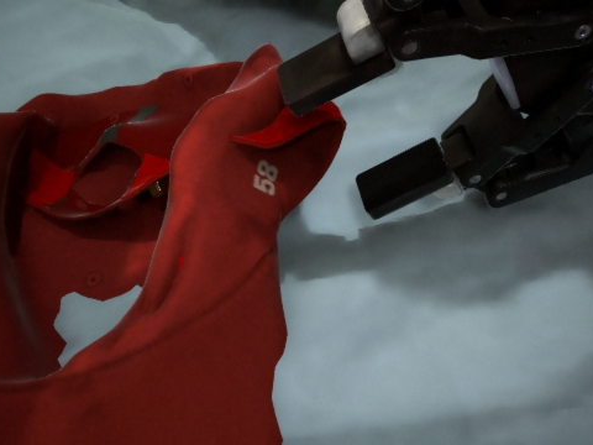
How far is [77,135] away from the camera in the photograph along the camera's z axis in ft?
1.148

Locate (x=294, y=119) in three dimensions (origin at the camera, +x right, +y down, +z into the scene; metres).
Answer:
(-0.001, -0.038, 0.259)

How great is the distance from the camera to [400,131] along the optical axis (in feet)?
1.148

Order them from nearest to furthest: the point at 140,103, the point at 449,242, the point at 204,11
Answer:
1. the point at 449,242
2. the point at 140,103
3. the point at 204,11

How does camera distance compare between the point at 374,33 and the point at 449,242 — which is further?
the point at 449,242

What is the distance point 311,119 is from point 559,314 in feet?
0.404

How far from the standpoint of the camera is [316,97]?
0.234 meters

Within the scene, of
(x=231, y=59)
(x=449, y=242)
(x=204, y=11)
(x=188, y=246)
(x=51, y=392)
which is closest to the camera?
(x=51, y=392)

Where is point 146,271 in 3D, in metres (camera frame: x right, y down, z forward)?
(-0.063, 0.020, 0.297)

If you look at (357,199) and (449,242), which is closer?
(449,242)

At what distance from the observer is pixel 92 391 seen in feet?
0.725

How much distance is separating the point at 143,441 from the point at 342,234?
5.05 inches

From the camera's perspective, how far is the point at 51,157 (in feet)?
1.120

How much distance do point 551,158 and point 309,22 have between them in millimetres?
200

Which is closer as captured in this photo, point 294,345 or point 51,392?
point 51,392

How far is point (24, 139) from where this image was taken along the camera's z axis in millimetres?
325

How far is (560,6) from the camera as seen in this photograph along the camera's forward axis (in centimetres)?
22.2

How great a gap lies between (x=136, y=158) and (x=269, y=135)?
0.290 ft

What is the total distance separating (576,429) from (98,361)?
0.166 metres

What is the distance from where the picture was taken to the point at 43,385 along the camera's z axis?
0.728 ft

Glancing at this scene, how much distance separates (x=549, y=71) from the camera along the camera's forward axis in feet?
0.796

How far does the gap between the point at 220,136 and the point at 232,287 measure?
0.060 m

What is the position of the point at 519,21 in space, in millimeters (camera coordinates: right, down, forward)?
(70, -63, 218)
